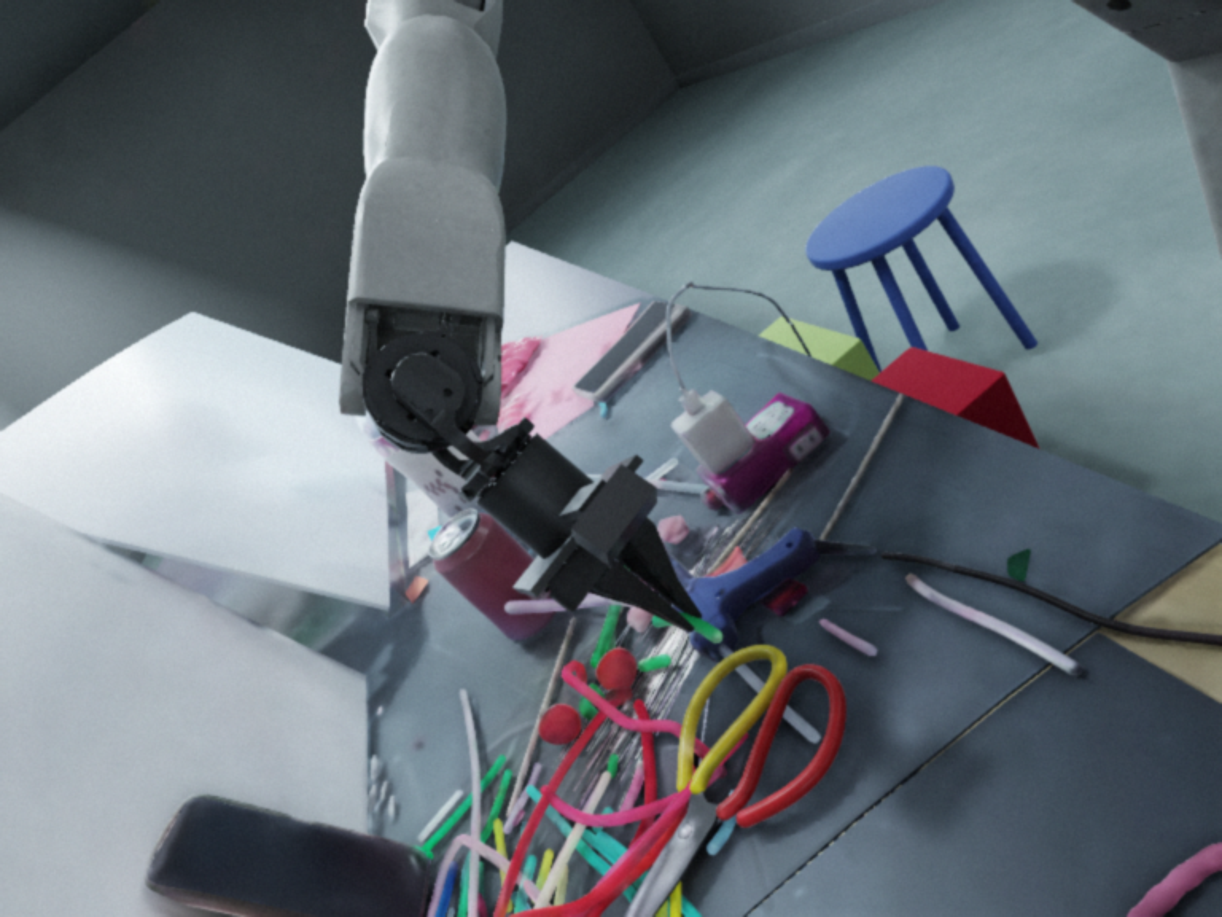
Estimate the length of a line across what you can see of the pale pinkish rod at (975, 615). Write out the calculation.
Real size ≈ 11.1 cm
Opposite edges: (905, 578), (1081, 671)
Apparent size = √((1081 - 905)² + (671 - 578)²) = 199 px
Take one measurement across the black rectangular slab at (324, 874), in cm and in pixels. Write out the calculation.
Real size ≈ 17.2 cm
Opposite edges: (157, 842), (426, 895)
Apparent size = √((426 - 157)² + (895 - 842)²) = 274 px
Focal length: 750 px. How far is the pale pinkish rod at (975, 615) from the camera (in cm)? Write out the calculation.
Distance = focal length · real size / apparent size = 750 · 11.1 / 199 = 41.8 cm
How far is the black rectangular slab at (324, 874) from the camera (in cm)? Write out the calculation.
Distance = focal length · real size / apparent size = 750 · 17.2 / 274 = 47.1 cm
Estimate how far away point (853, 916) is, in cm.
34.7
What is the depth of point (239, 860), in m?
0.476
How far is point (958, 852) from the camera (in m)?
0.340
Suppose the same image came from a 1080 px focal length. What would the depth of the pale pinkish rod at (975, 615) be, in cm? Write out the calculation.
Distance = focal length · real size / apparent size = 1080 · 11.1 / 199 = 60.2 cm
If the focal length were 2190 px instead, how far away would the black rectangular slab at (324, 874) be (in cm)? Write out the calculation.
Distance = focal length · real size / apparent size = 2190 · 17.2 / 274 = 137.5 cm
